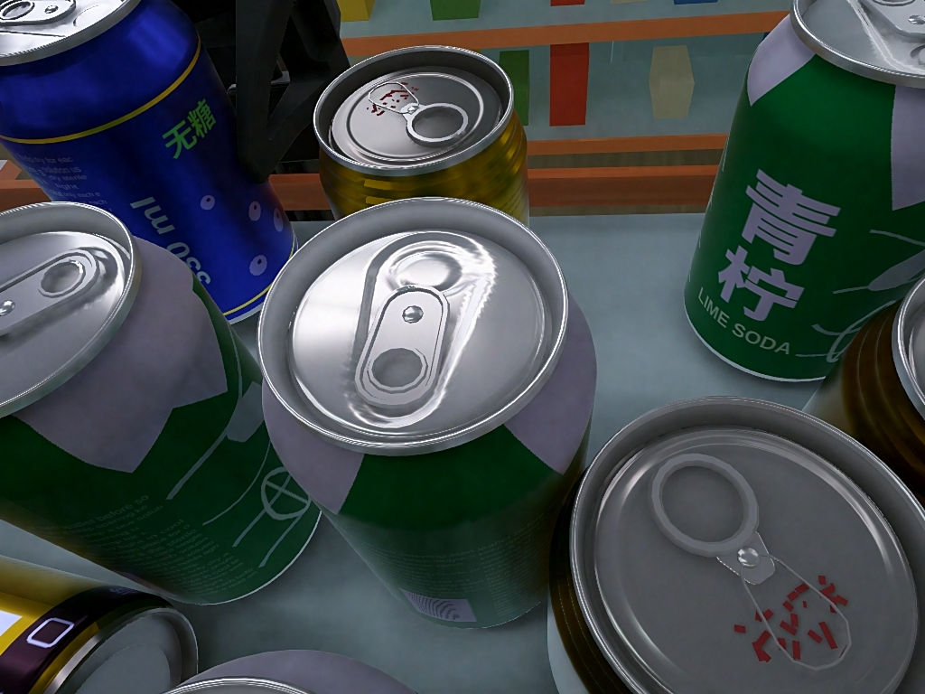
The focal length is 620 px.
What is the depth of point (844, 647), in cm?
9.5
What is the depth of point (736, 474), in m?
0.110
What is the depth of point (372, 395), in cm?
10.0
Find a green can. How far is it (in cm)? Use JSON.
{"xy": [410, 454], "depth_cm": 9.3}
